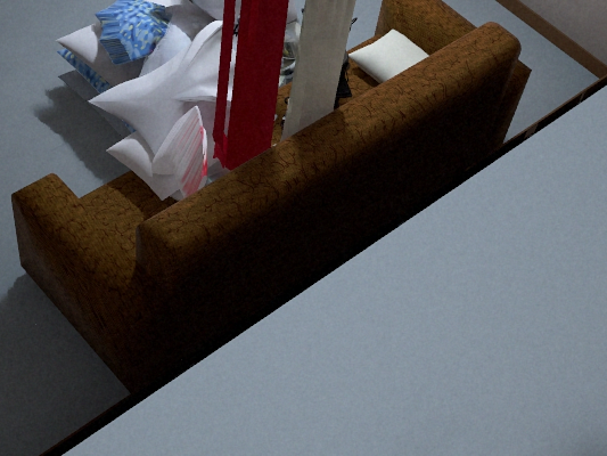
Q1. Is the surface at (275, 94) nearer to the camera than the surface at (403, 65), or the other way round?
[A] the surface at (403, 65)
[B] the surface at (275, 94)
A1. [B]

Q2. What's the distance to the white pillow at pixel (173, 153) from the camera position?
[A] 2.80 m
[B] 4.13 m
[C] 1.91 m
A2. [B]

Q3. What's the camera's distance to the surface at (139, 162)?
[A] 4.25 m
[B] 8.29 m
A3. [A]

